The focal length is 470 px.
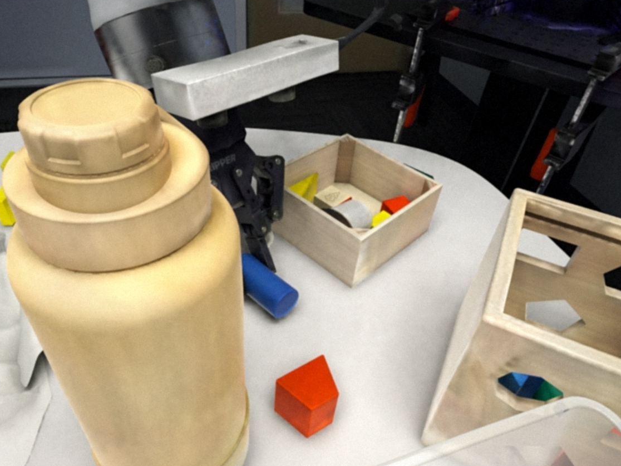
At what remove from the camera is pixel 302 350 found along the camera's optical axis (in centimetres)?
38.6

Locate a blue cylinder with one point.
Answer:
(270, 290)

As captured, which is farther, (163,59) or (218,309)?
(163,59)

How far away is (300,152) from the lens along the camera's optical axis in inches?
24.43

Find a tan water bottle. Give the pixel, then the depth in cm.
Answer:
(176, 382), 19.3 cm

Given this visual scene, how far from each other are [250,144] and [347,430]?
0.40 metres

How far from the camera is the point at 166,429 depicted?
21.2cm

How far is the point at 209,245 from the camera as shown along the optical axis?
0.17 metres

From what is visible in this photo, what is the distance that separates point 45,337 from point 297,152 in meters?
0.48

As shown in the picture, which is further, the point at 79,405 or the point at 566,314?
the point at 566,314

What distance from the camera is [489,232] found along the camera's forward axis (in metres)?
0.53

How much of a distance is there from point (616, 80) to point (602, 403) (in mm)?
417

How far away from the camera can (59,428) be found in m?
0.32

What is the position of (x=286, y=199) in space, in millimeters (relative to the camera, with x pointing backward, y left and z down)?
(-453, 23, -32)

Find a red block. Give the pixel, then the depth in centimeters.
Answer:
[315, 405], 30.6 centimeters

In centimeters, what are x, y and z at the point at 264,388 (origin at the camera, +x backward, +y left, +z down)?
(-35.7, 3.5, 11.9)

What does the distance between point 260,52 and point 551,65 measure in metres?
0.39

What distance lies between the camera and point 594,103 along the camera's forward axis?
55.5 cm

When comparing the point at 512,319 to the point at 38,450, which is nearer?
the point at 512,319

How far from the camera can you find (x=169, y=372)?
0.610 ft
